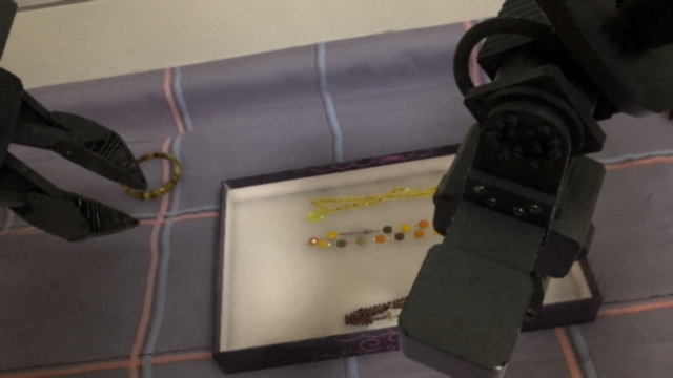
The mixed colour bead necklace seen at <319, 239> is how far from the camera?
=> About 63.6 centimetres
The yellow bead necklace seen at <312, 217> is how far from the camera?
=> About 65.4 centimetres
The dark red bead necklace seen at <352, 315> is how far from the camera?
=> About 57.7 centimetres
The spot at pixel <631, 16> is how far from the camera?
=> About 25.9 centimetres
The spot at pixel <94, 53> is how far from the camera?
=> About 77.9 centimetres
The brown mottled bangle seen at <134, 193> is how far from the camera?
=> About 70.7 centimetres
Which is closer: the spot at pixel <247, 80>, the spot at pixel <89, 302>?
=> The spot at pixel <89, 302>
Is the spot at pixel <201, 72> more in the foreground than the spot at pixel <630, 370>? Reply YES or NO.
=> NO
